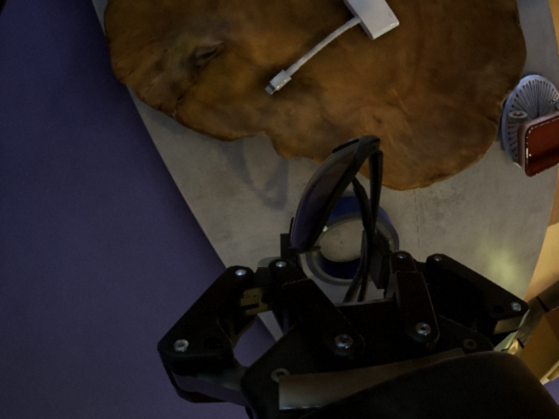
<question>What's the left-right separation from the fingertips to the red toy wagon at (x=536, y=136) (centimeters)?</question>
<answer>21.1 centimeters right.</answer>
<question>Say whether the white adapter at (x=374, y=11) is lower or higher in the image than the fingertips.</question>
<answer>Higher.</answer>
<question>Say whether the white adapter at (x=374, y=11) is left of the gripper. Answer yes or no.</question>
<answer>No.</answer>
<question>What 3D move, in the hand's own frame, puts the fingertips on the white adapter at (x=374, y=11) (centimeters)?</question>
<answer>3.8 centimeters right, then 16.3 centimeters up, then 2.9 centimeters forward.</answer>
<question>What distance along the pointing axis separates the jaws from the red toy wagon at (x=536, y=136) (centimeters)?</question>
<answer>2.0 centimeters.</answer>
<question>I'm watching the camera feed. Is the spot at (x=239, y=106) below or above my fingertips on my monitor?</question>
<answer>Above.</answer>
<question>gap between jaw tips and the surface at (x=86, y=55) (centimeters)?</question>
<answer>27.9 centimeters.</answer>
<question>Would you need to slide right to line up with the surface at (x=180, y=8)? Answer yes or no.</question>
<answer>No.</answer>
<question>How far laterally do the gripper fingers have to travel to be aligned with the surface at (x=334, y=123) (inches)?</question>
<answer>0.5 inches right.</answer>
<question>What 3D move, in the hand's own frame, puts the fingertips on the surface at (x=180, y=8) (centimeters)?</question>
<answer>10.3 centimeters left, then 16.9 centimeters up, then 3.6 centimeters forward.</answer>
